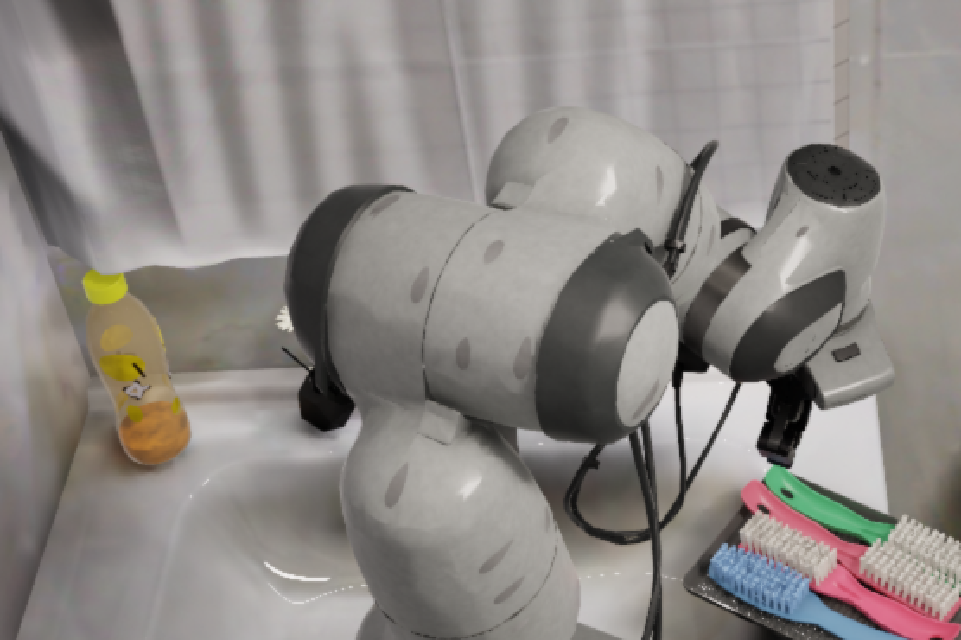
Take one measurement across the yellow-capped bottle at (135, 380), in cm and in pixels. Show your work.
Real span ≈ 6.2 cm
Endpoints: (105, 390), (169, 369)
Span in the image = sqrt((169 - 105)^2 + (390 - 369)^2) = 67 px
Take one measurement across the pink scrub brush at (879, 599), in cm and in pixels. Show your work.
Real span ≈ 21.3 cm
Endpoints: (745, 526), (952, 639)
Span in the image = sqrt((952 - 745)^2 + (639 - 526)^2) = 236 px
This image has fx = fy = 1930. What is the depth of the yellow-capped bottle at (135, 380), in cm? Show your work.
Distance = focal length * real span / span in the image = 1930 * 6.2 / 67 = 178.6 cm
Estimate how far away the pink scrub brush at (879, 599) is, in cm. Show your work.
Distance = focal length * real span / span in the image = 1930 * 21.3 / 236 = 174.2 cm
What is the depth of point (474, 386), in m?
0.981
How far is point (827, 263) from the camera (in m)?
1.366
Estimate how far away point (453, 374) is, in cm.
98.3
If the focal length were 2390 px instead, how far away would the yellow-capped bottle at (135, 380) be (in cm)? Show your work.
Distance = focal length * real span / span in the image = 2390 * 6.2 / 67 = 221.2 cm
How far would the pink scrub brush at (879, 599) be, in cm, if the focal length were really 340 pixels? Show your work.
Distance = focal length * real span / span in the image = 340 * 21.3 / 236 = 30.7 cm
